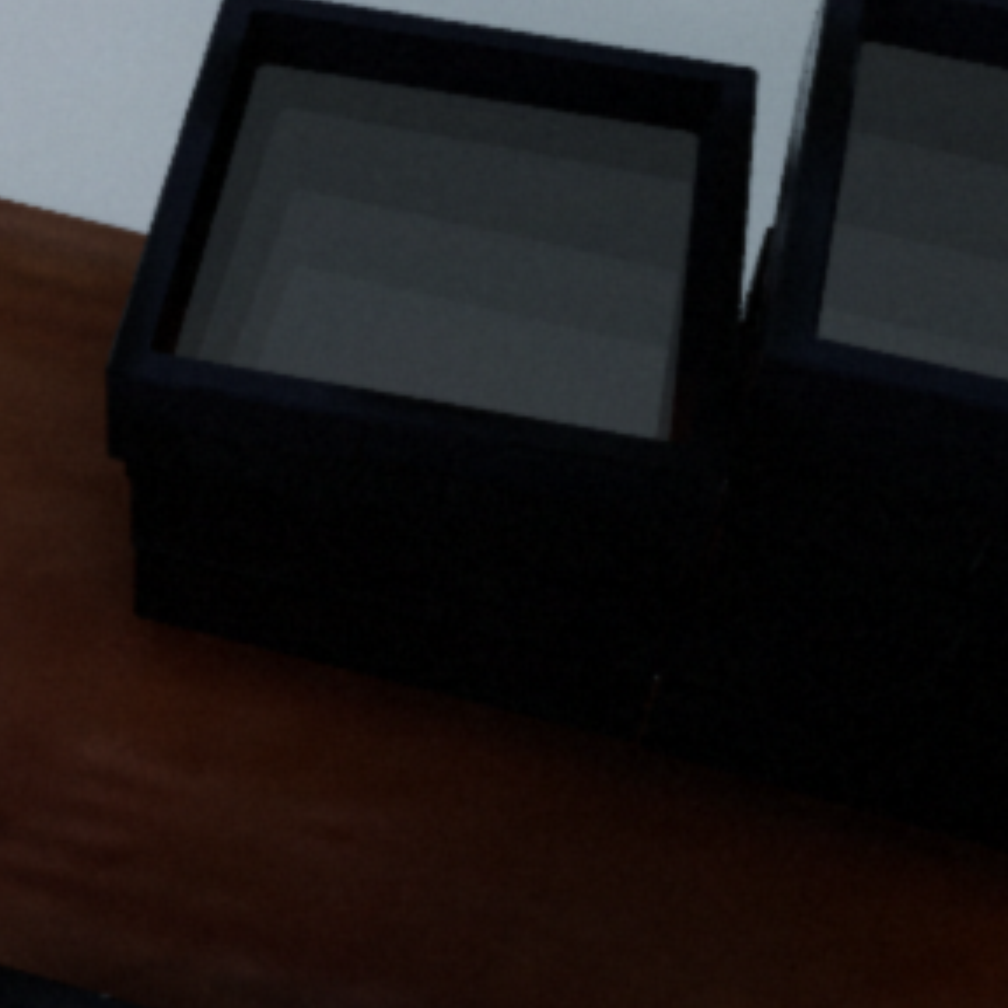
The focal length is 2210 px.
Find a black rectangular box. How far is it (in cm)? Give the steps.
Pixel: (596, 687)
Endpoints: (133, 584), (646, 708)
Span in the image = sqrt((646 - 133)^2 + (708 - 584)^2) = 528 px
True span: about 8.9 cm
Depth = focal length * true span / span in the image = 2210 * 8.9 / 528 = 37.3 cm
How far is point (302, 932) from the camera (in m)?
0.352
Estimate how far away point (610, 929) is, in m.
0.354
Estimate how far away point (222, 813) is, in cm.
36.5
